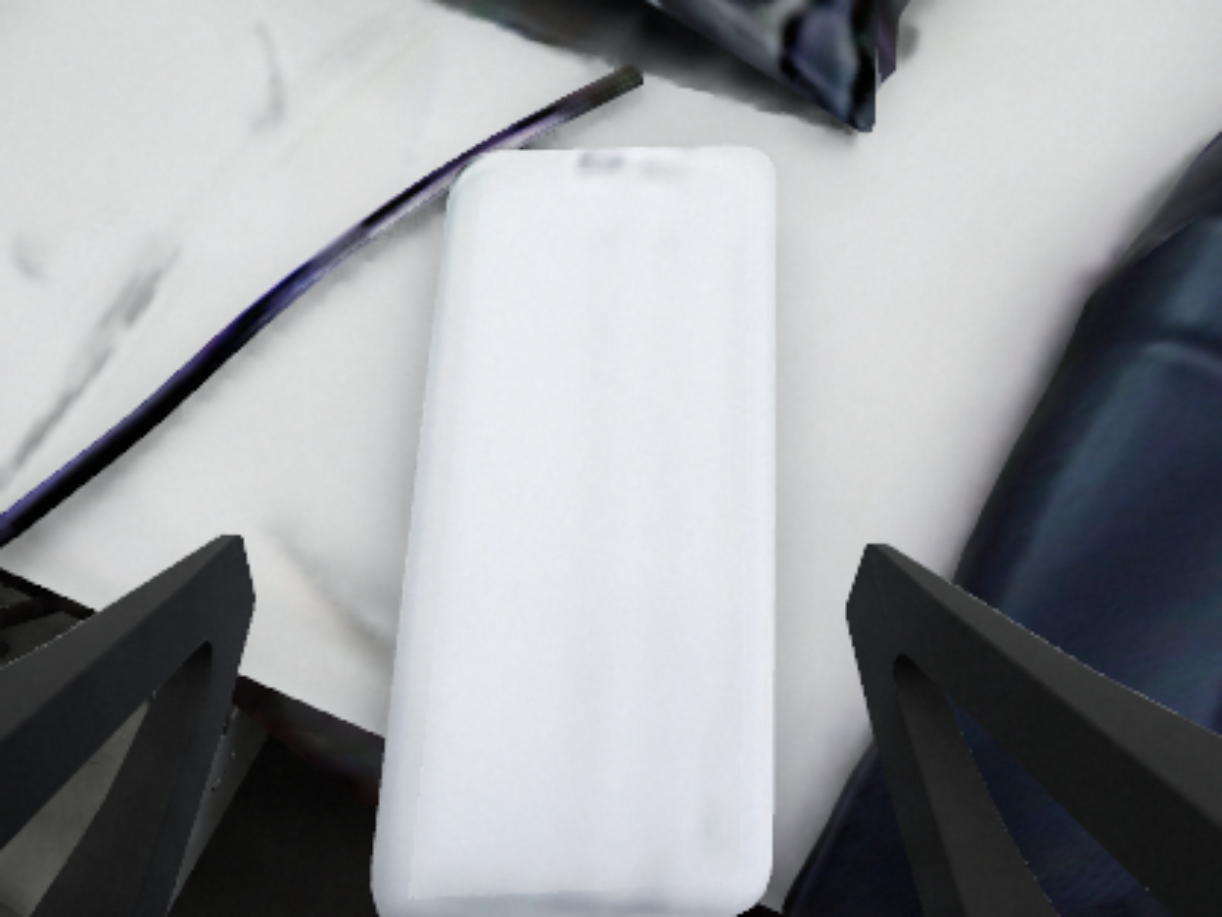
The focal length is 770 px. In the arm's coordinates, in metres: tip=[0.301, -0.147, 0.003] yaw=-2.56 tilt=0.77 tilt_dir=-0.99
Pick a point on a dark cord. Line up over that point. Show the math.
Dark cord: at (198, 365)
Where the gripper would land: (541, 568)
Error right in the image ≈ -0.078 m
Error up in the image ≈ 0.041 m
Image right, in the arm's axes = (cos(yaw), sin(yaw)) = (cos(-2.56), sin(-2.56)) = (-0.836, -0.549)
Image up, in the arm's axes = (-sin(yaw), cos(yaw)) = (0.549, -0.836)
Move = error right × image right + error up × image up = -0.078 × (-0.836, -0.549) + 0.041 × (0.549, -0.836) = (0.088, 0.009) m
Goal = tip + move = (0.301, -0.147) + (0.088, 0.009) = (0.389, -0.138) m
Distance to move = √(0.088² + 0.009²) = 0.088 m
Already lined up (within 0.02 m)? 0.088 ≥ 0.02, so no
